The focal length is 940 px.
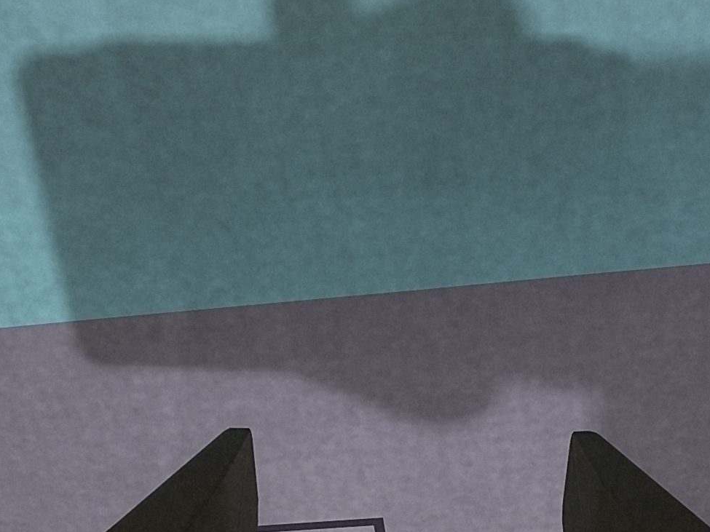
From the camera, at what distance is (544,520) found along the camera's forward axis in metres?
0.226

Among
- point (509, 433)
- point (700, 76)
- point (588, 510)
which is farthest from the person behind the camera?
point (509, 433)

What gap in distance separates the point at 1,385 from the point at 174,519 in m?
0.138

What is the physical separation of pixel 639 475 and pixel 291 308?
109mm

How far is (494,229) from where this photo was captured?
18.3 cm

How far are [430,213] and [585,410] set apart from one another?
0.062 metres

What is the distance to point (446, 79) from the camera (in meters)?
0.167

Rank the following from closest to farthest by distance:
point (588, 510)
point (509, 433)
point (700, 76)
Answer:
point (588, 510)
point (700, 76)
point (509, 433)

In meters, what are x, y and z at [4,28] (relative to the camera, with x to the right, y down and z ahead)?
(-0.061, -0.041, 0.165)

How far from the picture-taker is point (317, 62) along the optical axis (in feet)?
0.547

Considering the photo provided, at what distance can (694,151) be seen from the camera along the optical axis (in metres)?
0.173

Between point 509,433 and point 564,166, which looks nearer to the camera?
point 564,166

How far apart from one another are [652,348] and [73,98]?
126mm

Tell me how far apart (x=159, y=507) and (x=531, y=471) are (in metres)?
0.145

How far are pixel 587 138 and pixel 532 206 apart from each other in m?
0.017

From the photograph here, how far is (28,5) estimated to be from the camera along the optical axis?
0.534 feet

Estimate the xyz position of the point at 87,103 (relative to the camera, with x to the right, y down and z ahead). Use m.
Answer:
(-0.048, -0.029, 0.172)

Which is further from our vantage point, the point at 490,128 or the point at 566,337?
the point at 566,337

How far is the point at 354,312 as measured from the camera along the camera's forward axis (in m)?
0.195

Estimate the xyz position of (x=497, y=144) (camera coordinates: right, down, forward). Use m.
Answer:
(0.027, -0.023, 0.174)

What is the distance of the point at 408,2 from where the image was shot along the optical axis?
16.0cm

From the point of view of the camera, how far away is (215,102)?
0.561 ft

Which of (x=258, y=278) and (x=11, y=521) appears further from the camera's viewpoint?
(x=11, y=521)
